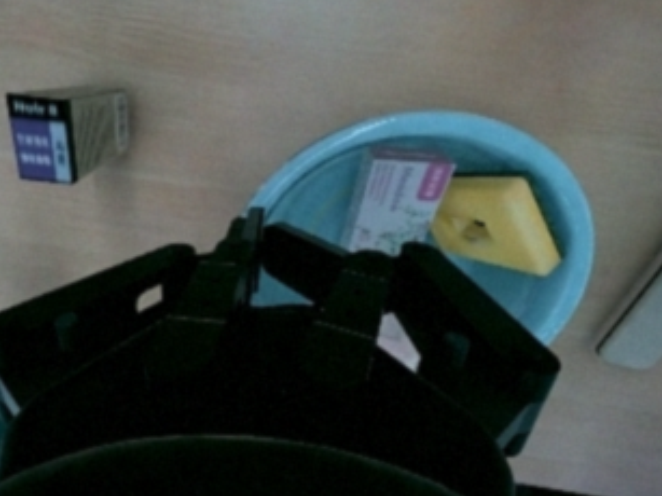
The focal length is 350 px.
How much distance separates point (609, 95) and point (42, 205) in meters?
0.455

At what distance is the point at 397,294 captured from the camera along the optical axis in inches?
4.80

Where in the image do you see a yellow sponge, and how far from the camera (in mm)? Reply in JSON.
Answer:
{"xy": [473, 212], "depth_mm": 252}

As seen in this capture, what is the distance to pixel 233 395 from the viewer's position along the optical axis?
6.2cm

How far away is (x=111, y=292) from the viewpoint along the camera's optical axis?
0.080m

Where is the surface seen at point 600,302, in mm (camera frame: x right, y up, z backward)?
(225, -45, -376)

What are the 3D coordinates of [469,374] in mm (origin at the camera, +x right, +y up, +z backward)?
(28, -27, -88)

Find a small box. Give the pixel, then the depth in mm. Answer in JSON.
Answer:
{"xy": [85, 124], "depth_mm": 177}

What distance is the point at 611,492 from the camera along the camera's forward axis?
50.7 cm

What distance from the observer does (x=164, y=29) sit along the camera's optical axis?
0.728 ft

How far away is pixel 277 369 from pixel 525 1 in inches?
11.57

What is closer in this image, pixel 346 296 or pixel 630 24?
pixel 346 296

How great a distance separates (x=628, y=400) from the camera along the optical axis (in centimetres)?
43.7

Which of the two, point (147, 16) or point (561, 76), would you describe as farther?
point (561, 76)

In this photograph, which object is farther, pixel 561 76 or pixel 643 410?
pixel 643 410

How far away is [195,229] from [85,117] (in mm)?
135

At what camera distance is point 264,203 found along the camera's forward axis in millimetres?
211

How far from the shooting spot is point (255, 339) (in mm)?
76

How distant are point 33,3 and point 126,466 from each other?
0.327 m
